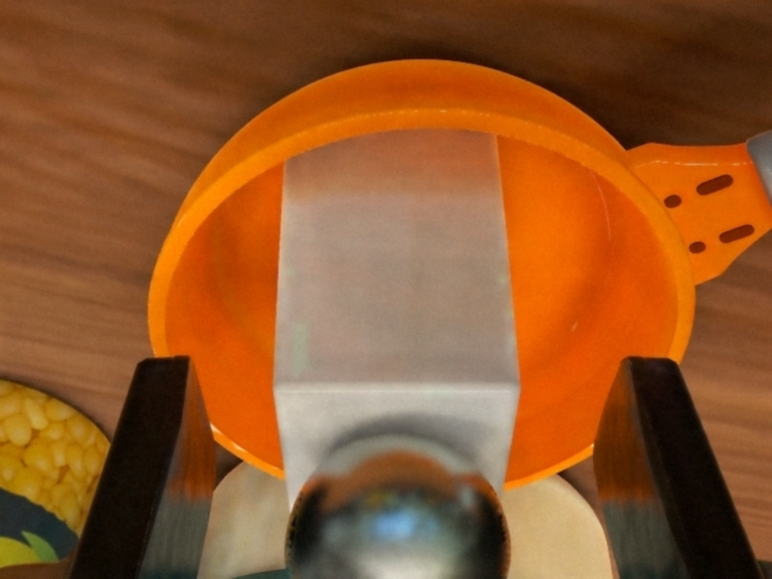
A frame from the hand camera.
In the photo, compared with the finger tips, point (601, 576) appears lower.
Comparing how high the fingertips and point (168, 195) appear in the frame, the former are lower.
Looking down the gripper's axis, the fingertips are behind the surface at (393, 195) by 0.025 metres.
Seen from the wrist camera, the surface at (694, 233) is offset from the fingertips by 0.043 metres right.
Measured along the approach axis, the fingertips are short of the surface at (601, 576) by 0.029 metres.
